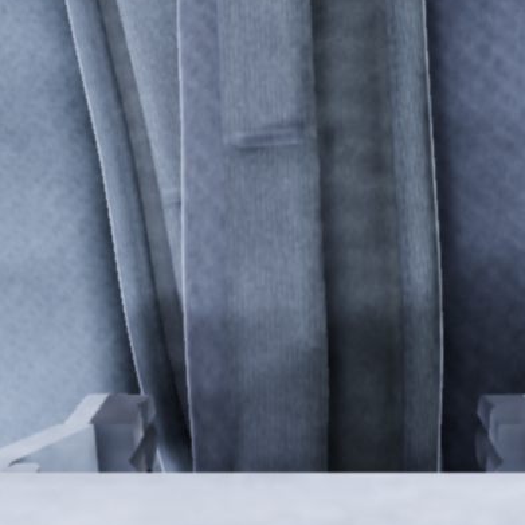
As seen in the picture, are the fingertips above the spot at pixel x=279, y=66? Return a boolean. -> False.
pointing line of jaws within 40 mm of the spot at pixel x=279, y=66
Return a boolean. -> False
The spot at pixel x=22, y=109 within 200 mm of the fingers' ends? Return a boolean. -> True
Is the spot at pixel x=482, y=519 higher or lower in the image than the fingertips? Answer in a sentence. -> In the image, the spot at pixel x=482, y=519 appears lower than the fingertips.
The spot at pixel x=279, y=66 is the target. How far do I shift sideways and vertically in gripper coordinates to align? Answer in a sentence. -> The gripper should go 8 mm left and 82 mm up.
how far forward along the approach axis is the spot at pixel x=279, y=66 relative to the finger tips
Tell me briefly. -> Roughly 17 mm ahead of the tips.
